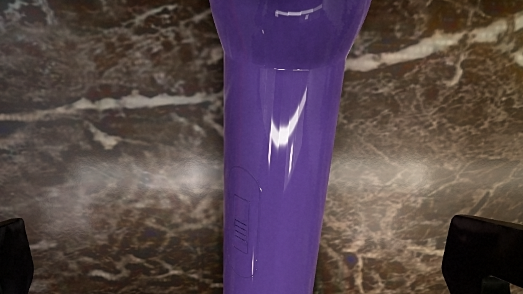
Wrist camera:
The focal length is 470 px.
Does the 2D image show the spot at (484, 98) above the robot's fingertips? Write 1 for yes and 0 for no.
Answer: 1.
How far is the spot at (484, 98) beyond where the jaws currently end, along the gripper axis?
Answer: The spot at (484, 98): 7.0 cm.
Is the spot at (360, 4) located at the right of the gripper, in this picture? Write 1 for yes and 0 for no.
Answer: 1
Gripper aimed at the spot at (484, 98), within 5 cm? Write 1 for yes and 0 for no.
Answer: 0
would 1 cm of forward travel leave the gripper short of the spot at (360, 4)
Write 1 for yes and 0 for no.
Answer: 1
